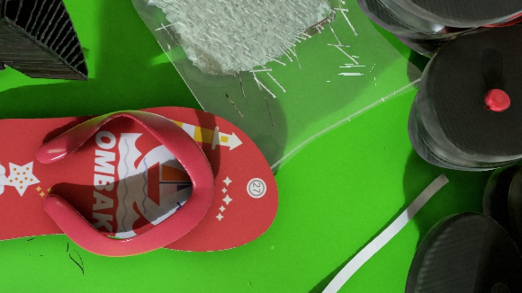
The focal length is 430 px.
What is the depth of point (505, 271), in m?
0.24
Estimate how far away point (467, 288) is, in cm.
23.4
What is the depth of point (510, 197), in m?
0.26
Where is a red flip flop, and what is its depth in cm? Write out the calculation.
Position in the image: (40, 189)
Edges: (105, 114), (113, 257)
Size in the image = √((113 − 105)² + (257 − 114)²) = 143 px
Actual size ≈ 7.1 cm
Distance = focal length × actual size / size in the image = 430 × 7.1 / 143 = 21.3 cm
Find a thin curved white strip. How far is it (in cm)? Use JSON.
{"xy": [433, 187], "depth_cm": 29.1}
